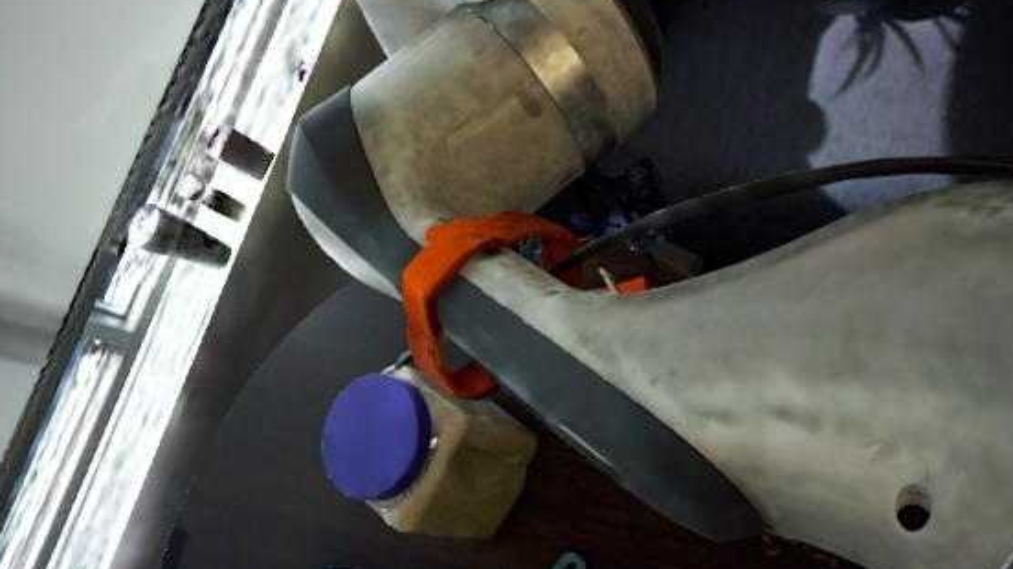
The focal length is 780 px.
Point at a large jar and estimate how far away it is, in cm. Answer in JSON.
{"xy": [457, 474], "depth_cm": 59.7}
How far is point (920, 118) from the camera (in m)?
1.198
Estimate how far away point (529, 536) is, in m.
0.646
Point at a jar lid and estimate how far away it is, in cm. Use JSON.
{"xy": [388, 450], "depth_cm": 56.3}
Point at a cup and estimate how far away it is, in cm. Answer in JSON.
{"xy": [195, 246], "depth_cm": 122.8}
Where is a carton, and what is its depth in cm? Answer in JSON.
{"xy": [254, 158], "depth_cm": 129.3}
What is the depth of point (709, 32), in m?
1.458
